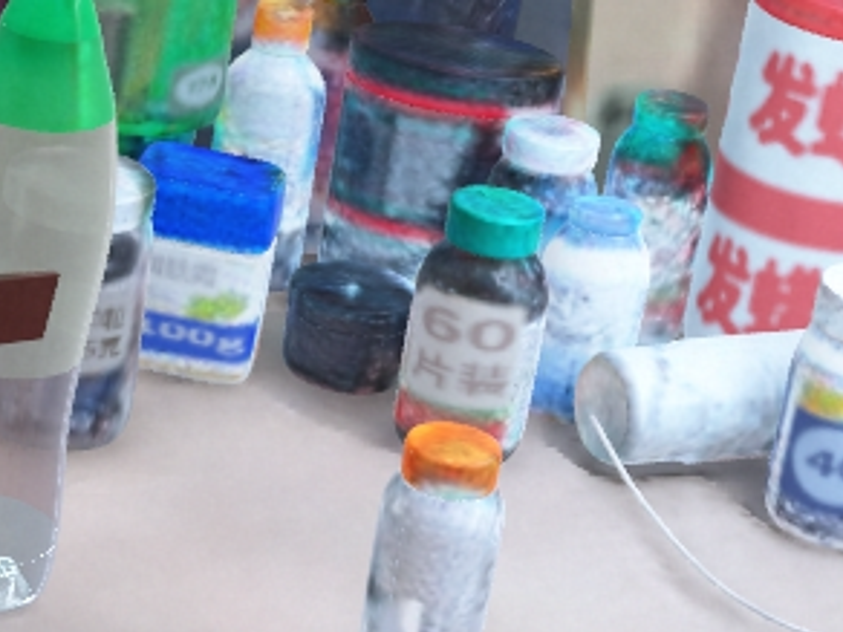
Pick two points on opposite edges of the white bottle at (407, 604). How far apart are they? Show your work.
Actual span ~ 4.2 cm
Edges: (364, 597), (484, 618)
Span in pixels = sqrt((484 - 364)**2 + (618 - 597)**2) = 122 px
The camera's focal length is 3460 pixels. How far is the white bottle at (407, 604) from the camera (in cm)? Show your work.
Distance from the camera = focal length * actual span / span in pixels = 3460 * 4.2 / 122 = 119.1 cm
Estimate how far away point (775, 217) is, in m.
1.511
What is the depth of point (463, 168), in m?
1.521
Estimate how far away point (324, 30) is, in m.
1.559
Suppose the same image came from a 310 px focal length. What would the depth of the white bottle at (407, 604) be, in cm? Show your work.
Distance from the camera = focal length * actual span / span in pixels = 310 * 4.2 / 122 = 10.7 cm
